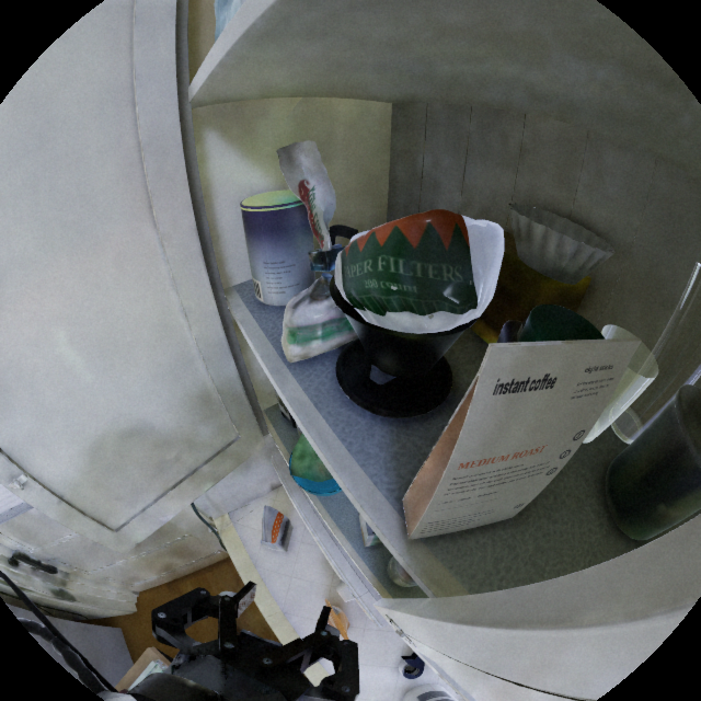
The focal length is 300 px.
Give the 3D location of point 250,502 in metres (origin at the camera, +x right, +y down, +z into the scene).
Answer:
(-0.303, 0.459, 0.776)

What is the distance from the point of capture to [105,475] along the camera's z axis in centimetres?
29.5

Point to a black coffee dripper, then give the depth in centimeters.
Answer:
(433,376), 28.1 centimeters

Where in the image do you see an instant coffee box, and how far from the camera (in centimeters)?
[529,427], 10.1 centimeters

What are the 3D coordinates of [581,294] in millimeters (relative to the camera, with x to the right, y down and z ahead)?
(251, -61, 249)

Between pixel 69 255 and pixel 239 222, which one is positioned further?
pixel 239 222

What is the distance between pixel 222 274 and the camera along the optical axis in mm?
396

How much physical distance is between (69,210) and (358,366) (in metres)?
0.33

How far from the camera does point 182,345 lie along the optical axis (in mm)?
337

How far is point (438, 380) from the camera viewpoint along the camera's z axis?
0.28 m

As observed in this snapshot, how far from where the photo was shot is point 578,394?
0.09 metres

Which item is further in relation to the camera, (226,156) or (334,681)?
(226,156)

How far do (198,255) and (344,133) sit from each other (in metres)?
0.28

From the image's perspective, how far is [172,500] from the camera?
41.4 centimetres

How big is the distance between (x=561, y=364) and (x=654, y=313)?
0.28 metres

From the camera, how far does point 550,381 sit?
8.8 centimetres

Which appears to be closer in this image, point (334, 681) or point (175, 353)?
point (334, 681)

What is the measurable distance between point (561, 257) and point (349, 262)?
18.2 cm

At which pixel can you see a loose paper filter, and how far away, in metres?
(542, 251), 0.209 metres

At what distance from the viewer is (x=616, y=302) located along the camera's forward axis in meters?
0.23
